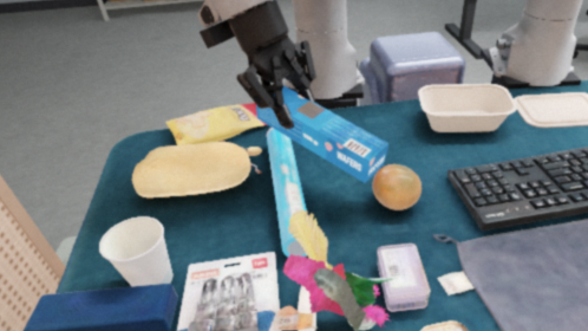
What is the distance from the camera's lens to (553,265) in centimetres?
54.4

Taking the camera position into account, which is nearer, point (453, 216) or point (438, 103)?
point (453, 216)

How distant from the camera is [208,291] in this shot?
559 millimetres

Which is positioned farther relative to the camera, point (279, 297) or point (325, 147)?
point (325, 147)

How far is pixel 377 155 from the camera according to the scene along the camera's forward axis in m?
0.609

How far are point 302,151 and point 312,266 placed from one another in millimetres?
415

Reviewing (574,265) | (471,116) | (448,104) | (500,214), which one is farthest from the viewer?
(448,104)

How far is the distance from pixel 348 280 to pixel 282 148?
0.349 m

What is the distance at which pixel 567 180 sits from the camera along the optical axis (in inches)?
25.56

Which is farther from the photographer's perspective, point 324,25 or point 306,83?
point 324,25

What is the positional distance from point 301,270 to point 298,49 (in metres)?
0.385

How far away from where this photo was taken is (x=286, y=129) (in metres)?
0.688

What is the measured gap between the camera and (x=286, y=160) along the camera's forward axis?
0.736m

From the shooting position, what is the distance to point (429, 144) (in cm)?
80.5

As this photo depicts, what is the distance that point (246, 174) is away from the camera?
29.11 inches

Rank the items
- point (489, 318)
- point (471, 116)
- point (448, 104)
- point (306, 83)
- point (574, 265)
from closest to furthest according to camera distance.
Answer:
1. point (489, 318)
2. point (574, 265)
3. point (306, 83)
4. point (471, 116)
5. point (448, 104)

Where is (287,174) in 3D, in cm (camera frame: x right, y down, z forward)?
(-0.8, 1.5, 70.3)

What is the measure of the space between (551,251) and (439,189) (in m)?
0.198

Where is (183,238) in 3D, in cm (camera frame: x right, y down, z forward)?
(-16.5, 11.2, 67.4)

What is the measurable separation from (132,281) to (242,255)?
5.72 inches

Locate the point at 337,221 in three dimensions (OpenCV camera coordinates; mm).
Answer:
(69, 88, 665)

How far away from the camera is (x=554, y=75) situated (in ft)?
3.019

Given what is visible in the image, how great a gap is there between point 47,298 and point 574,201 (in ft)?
2.443
